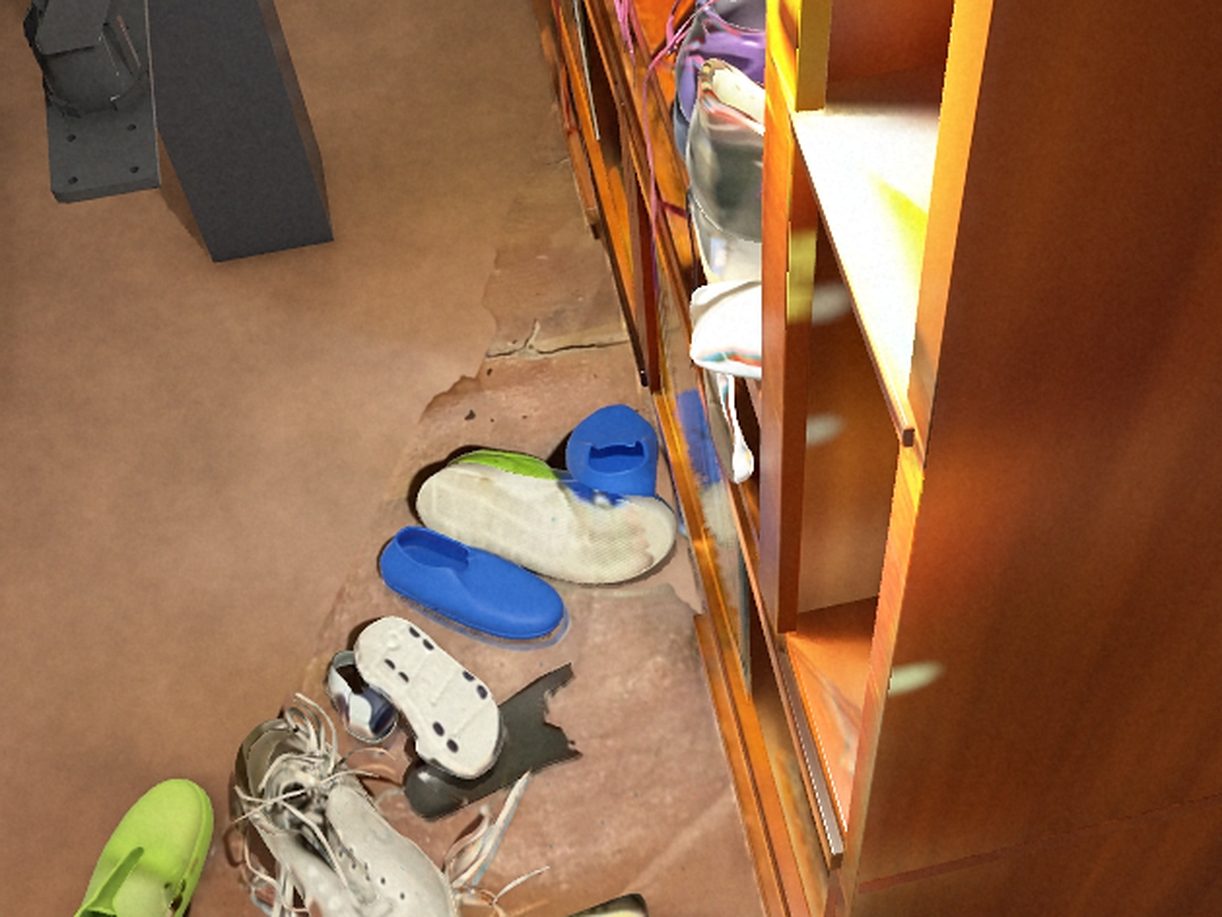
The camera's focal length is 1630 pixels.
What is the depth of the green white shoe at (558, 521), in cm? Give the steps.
Real size ≈ 25.6 cm
Opposite edges: (426, 481), (665, 554)
Apparent size = √((665 − 426)² + (554 − 481)²) = 250 px
Depth = focal length × real size ÷ apparent size = 1630 × 25.6 ÷ 250 = 166.9 cm
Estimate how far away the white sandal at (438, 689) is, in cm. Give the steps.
Real size ≈ 7.4 cm
Opposite edges: (403, 716), (466, 670)
Apparent size = √((466 − 403)² + (716 − 670)²) = 78 px
Depth = focal length × real size ÷ apparent size = 1630 × 7.4 ÷ 78 = 154.6 cm
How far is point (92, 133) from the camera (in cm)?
110.5
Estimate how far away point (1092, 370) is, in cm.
56.1
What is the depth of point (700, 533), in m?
1.55
